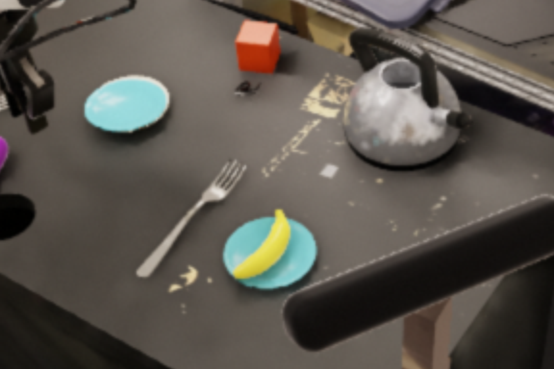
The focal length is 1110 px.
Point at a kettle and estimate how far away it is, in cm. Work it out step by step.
Location: (376, 116)
Edge pixels: (402, 38), (402, 170)
Apparent span = 170 - 38 = 132 px
Real span ~ 15.2 cm
Distance from the camera = focal length * real span / apparent span = 1110 * 15.2 / 132 = 127.8 cm
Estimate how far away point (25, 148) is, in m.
1.339
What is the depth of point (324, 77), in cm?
140.6
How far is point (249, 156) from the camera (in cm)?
131.6
